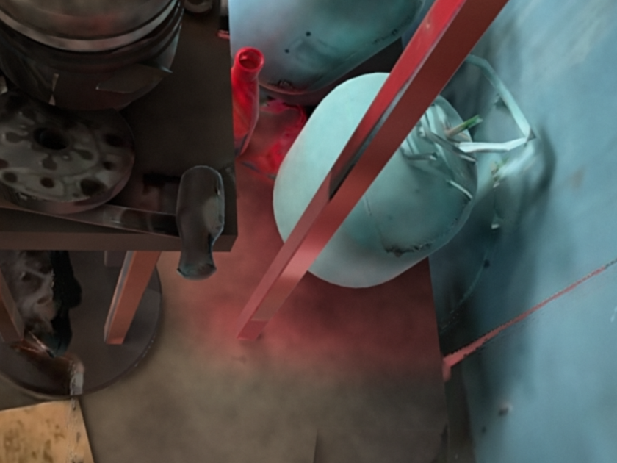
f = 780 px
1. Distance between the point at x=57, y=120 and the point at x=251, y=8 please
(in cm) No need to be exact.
Estimated: 71cm.
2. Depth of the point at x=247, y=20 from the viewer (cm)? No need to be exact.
Somewhere near 117cm.
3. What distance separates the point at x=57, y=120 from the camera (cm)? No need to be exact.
Somewhere near 50cm.
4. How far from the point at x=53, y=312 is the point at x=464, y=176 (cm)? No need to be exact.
They're about 58cm apart.
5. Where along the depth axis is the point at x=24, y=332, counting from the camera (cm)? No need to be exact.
Around 104cm.
